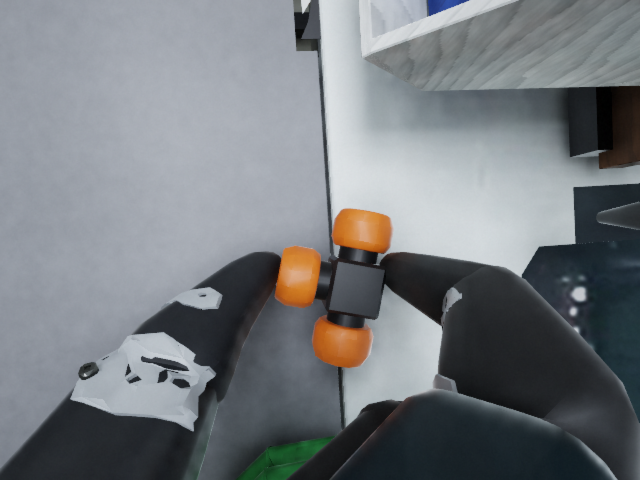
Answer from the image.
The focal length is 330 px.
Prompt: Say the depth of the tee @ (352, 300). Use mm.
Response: Close to 95 mm.

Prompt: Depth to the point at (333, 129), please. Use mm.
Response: Around 125 mm.

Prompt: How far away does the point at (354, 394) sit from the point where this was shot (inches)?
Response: I'd estimate 5.1 in.

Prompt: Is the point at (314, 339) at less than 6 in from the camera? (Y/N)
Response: Y.

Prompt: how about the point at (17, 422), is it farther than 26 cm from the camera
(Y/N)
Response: N.

